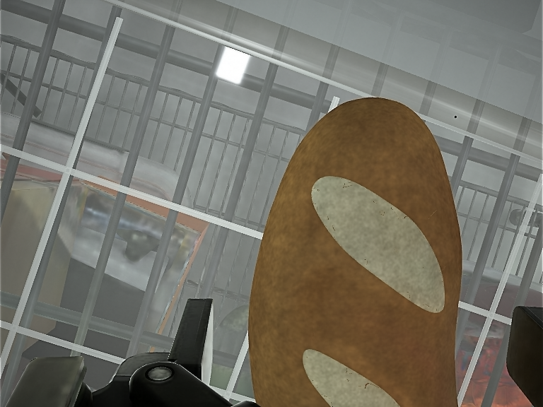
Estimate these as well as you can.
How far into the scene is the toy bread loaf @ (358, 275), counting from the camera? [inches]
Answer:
5.7 in
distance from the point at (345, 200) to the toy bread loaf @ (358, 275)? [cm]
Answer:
2.0 cm
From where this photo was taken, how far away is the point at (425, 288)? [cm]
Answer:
14.8 cm
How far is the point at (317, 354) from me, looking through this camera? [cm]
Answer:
14.8 cm
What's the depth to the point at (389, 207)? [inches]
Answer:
5.7 in
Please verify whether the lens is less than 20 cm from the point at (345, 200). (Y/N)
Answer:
Y
